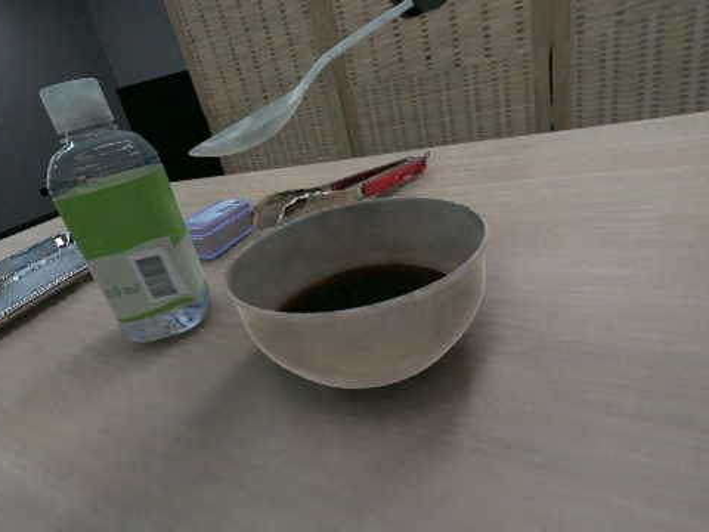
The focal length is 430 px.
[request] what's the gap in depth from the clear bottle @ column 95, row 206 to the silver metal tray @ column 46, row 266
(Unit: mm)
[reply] Approx. 252 millimeters
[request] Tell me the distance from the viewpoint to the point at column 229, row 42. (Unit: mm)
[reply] Approx. 1214 millimeters
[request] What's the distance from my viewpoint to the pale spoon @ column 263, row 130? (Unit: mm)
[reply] Approx. 155 millimeters
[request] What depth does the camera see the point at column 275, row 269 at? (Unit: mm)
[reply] Approx. 234 millimeters
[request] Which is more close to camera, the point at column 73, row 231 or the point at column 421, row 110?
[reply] The point at column 73, row 231
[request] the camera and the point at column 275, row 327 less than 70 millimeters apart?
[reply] No
